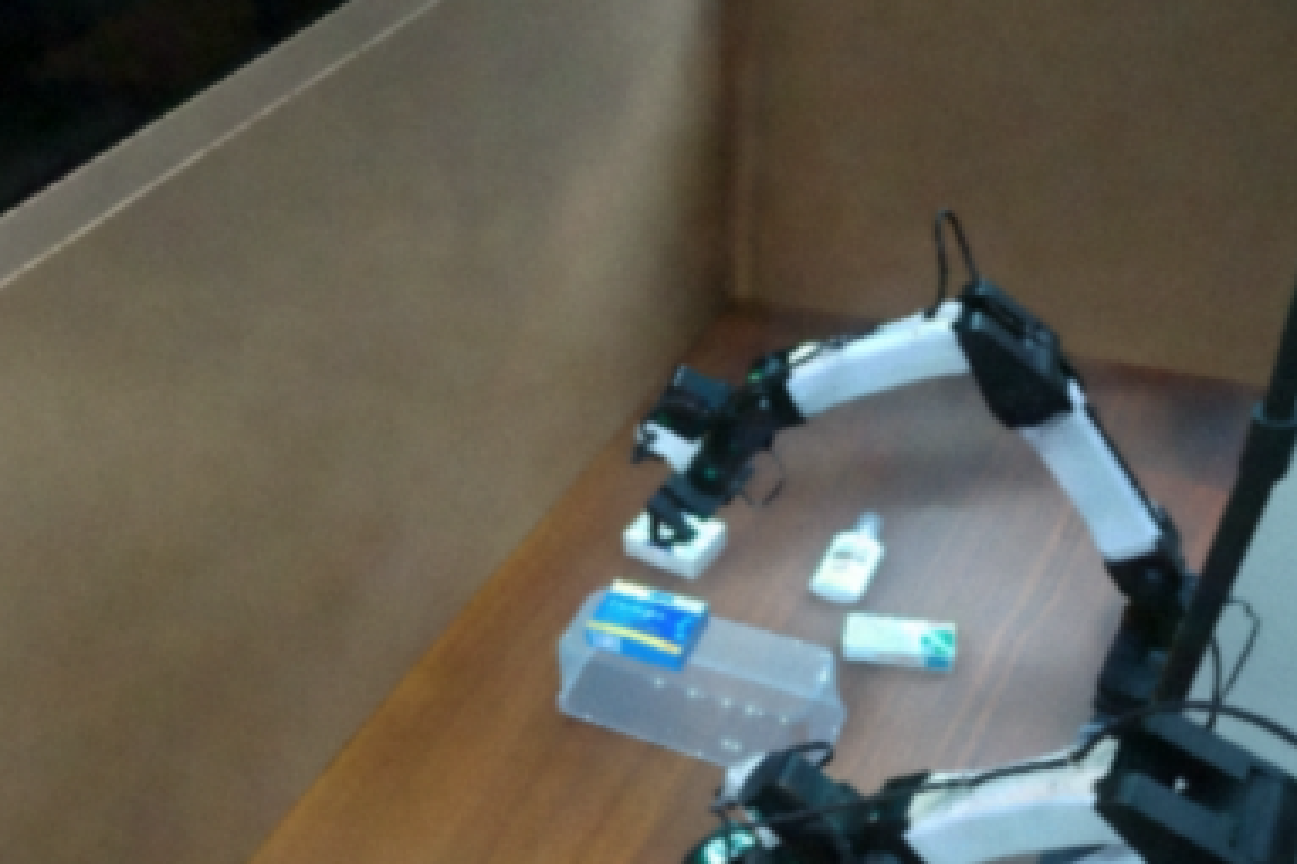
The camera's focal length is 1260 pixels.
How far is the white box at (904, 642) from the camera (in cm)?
137.2
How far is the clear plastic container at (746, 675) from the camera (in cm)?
138.1
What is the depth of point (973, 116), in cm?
169.8
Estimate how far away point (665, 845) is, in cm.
132.4
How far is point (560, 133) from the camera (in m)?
1.511
